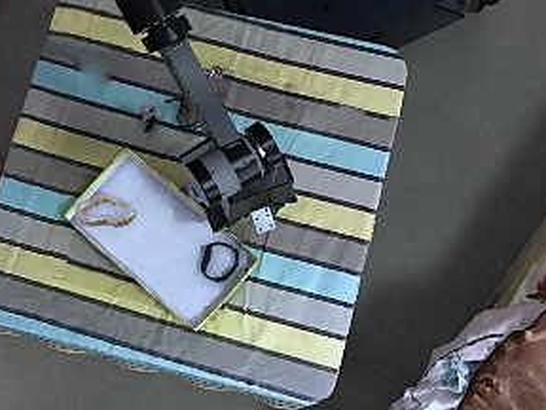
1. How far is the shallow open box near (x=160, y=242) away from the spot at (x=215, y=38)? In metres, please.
0.36 m.
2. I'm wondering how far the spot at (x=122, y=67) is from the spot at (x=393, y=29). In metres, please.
0.68 m.
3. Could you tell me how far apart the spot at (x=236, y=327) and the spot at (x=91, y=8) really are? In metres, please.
0.60 m.
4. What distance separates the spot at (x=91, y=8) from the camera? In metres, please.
1.63 m.
